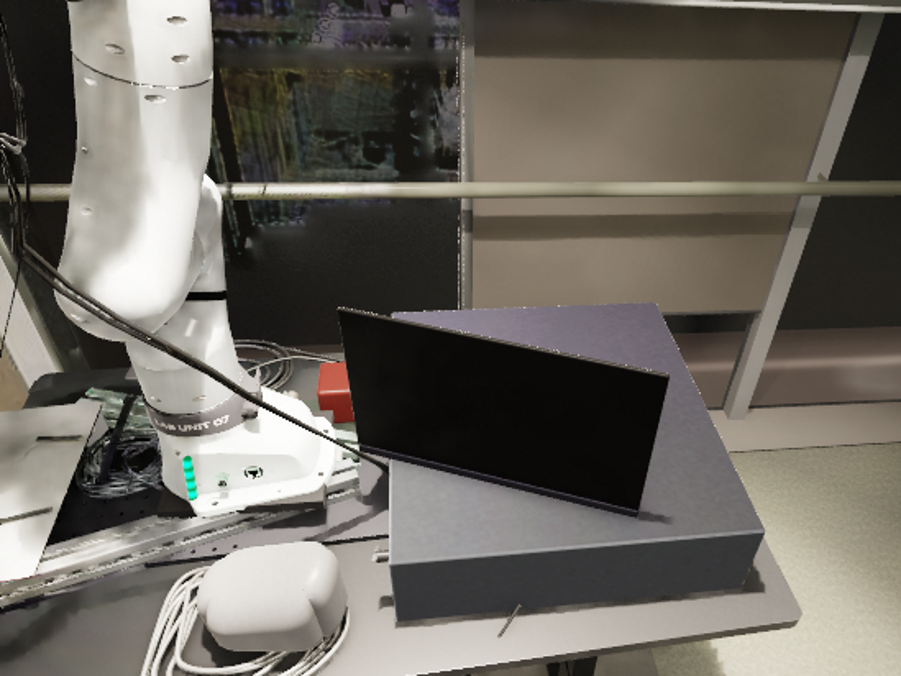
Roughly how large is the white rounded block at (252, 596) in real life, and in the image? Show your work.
True size ≈ 16.0 cm
Opposite edges: (196, 596), (347, 596)
Size in pixels = 347 - 196 = 151 px
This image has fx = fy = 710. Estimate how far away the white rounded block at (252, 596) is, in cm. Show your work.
Distance from the camera = focal length × true size / size in pixels = 710 × 16.0 / 151 = 75.2 cm
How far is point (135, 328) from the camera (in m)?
0.64
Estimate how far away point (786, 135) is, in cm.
185.2
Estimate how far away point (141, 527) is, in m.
0.88
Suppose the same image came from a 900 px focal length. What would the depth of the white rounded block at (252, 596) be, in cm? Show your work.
Distance from the camera = focal length × true size / size in pixels = 900 × 16.0 / 151 = 95.4 cm
